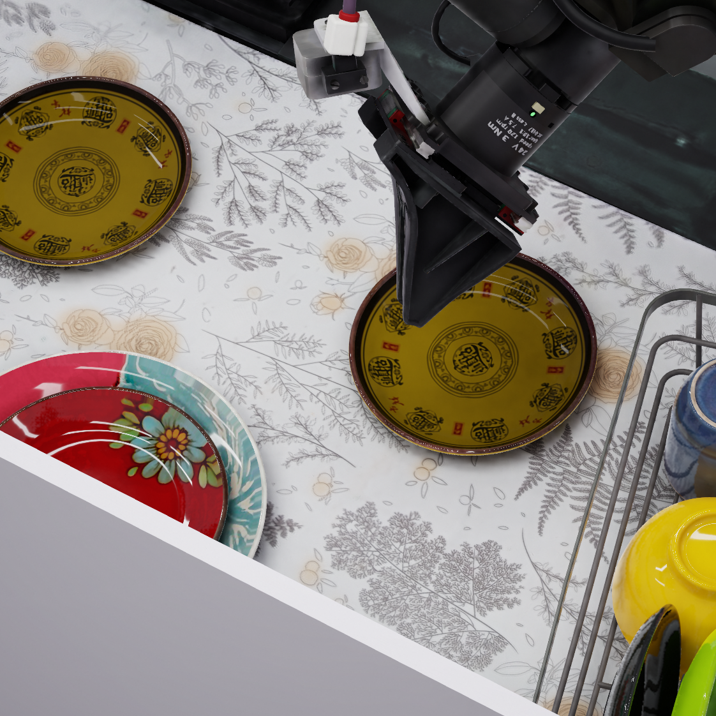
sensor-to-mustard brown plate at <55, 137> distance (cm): 177
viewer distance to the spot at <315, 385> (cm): 166
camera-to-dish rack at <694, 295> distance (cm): 155
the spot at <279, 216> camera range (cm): 173
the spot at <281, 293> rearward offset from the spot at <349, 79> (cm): 27
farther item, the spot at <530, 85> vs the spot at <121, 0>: spot at <121, 0>
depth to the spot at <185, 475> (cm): 161
